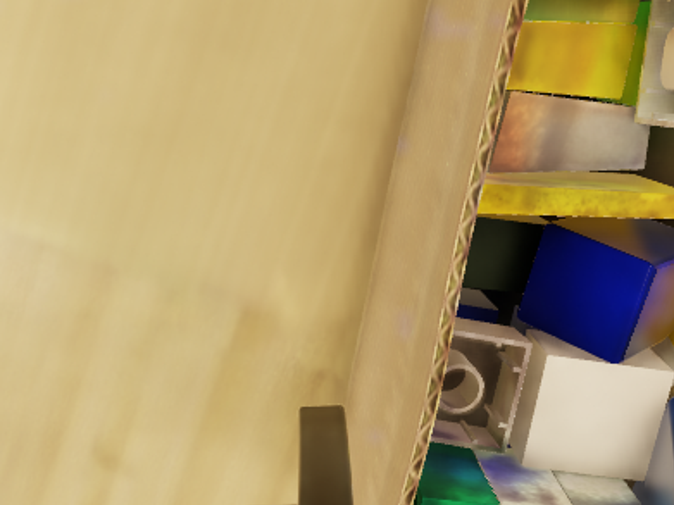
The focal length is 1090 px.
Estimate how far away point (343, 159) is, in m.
0.32
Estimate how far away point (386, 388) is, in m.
0.27
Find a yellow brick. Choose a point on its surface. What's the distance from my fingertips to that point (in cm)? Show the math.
Where the fingertips would meet: at (543, 438), depth ≈ 17.0 cm
Yellow brick: at (600, 62), depth ≈ 27.8 cm
Ahead = object depth - fingertip depth = 27.8 - 17.0 = 10.8 cm
Right of the fingertips ≈ 4.3 cm
Down from the fingertips ≈ -8.9 cm
Total distance = √(ahead² + right² + down²) = √(10.8² + 4.3² + (-8.9)²) = 14.6 cm
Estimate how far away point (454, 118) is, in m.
0.24
